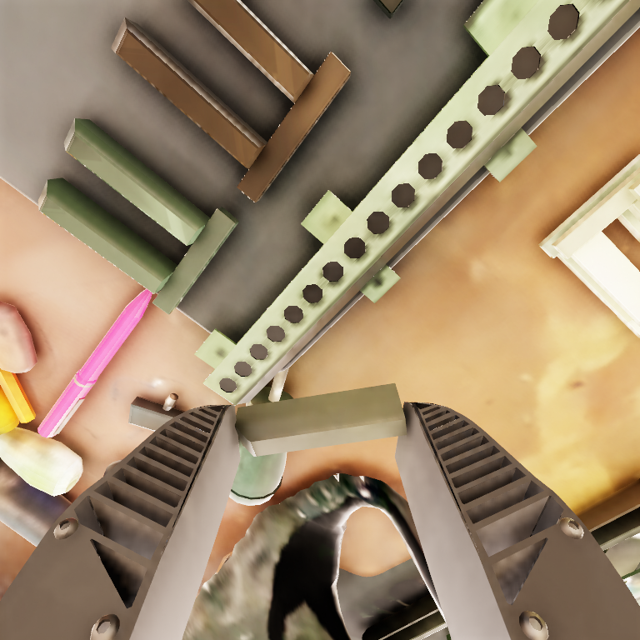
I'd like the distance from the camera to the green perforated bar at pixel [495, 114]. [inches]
Approx. 4.0 in
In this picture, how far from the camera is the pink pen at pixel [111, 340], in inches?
Approx. 6.8 in
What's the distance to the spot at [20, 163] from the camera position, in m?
Approx. 0.127 m
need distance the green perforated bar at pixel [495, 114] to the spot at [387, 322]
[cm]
Approx. 9.2 cm
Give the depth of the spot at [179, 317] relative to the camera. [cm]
Approx. 17.6 cm
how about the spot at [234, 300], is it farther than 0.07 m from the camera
Yes
